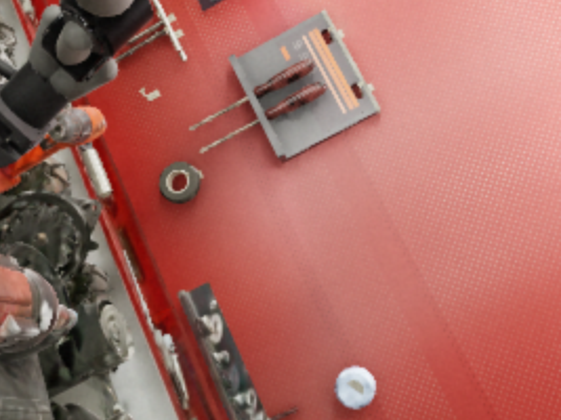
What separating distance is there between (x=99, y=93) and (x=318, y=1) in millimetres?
386

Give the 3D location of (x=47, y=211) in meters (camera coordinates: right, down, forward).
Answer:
(-0.300, 0.002, 0.817)

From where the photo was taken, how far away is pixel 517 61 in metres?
0.946

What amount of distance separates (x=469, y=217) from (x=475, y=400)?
0.811 feet

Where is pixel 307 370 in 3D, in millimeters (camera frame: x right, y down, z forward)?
(38, 228, 916)

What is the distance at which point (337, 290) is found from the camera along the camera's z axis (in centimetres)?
93.0

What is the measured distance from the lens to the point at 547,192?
2.965 ft

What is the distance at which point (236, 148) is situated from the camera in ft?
3.285

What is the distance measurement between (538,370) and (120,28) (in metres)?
0.677

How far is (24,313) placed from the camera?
1.529 feet

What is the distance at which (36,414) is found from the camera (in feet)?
2.270

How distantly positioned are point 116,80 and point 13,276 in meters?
0.661

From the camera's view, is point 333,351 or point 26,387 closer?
point 26,387

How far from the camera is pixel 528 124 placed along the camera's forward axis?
92.6 centimetres

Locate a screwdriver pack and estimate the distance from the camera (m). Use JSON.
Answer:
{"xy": [297, 133], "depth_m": 0.973}

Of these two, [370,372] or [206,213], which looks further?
[206,213]

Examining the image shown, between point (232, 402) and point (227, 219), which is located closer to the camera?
point (232, 402)

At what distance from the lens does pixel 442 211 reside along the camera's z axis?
3.034 feet
